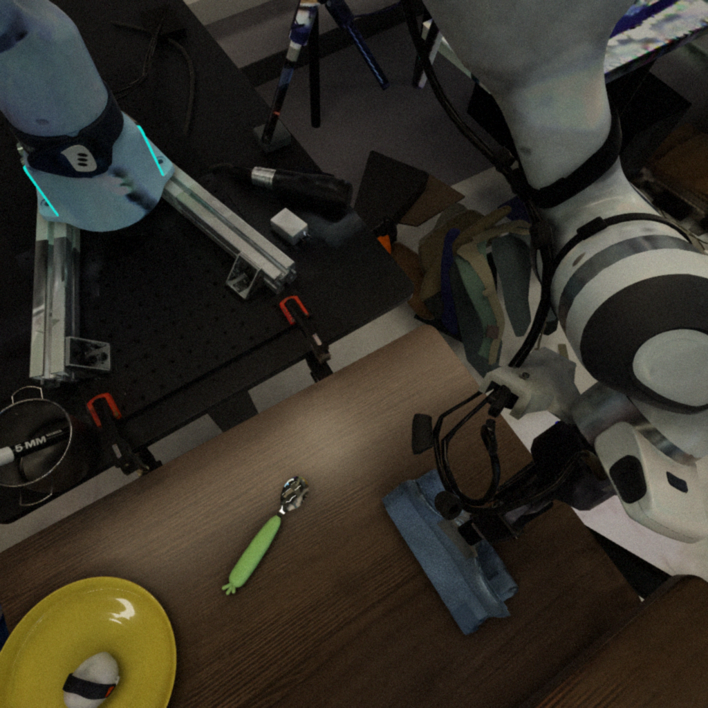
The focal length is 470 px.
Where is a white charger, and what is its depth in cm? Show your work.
Location: (291, 231)
Endpoints: (275, 215), (303, 237)
Apparent size = √((303 − 275)² + (237 − 215)²) = 36 px
True size ≈ 5.2 cm
Distance from the camera = focal length × true size / apparent size = 470 × 5.2 / 36 = 67.9 cm
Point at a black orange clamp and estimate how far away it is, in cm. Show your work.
Location: (101, 416)
Endpoints: (90, 400), (145, 474)
Apparent size = √((145 − 90)² + (474 − 400)²) = 92 px
True size ≈ 11.3 cm
Distance from the camera = focal length × true size / apparent size = 470 × 11.3 / 92 = 57.7 cm
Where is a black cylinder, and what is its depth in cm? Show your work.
Location: (279, 181)
Endpoints: (233, 166), (352, 196)
Apparent size = √((352 − 233)² + (196 − 166)²) = 123 px
True size ≈ 19.7 cm
Distance from the camera = focal length × true size / apparent size = 470 × 19.7 / 123 = 75.3 cm
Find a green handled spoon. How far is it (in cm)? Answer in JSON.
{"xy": [252, 558], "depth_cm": 53.5}
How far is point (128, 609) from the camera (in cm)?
52.0
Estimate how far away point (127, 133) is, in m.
0.579
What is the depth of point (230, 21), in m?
1.654
